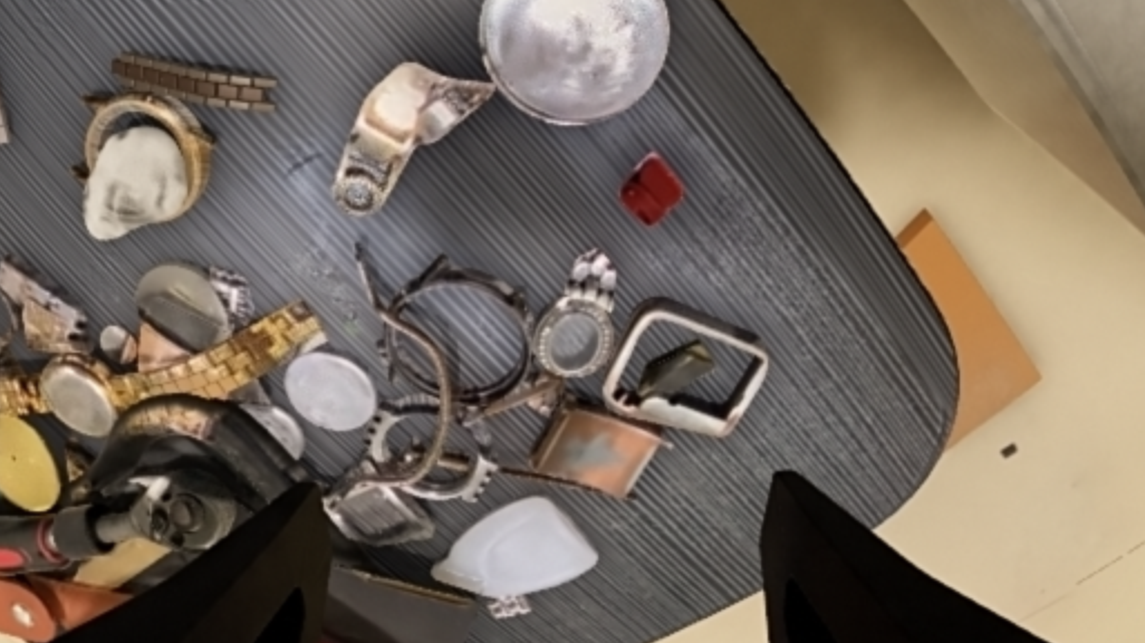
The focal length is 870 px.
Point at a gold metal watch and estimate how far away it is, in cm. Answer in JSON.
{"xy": [273, 344], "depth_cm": 25.0}
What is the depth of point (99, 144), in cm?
22.6
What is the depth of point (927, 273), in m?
0.488
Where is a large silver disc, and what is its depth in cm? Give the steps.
Position in the image: (576, 56)
Edges: (480, 31), (669, 31)
Span in pixels = 669 - 480 = 189 px
True span ~ 4.5 cm
Distance = focal length * true span / span in pixels = 870 * 4.5 / 189 = 20.7 cm
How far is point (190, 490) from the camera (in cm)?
24.7
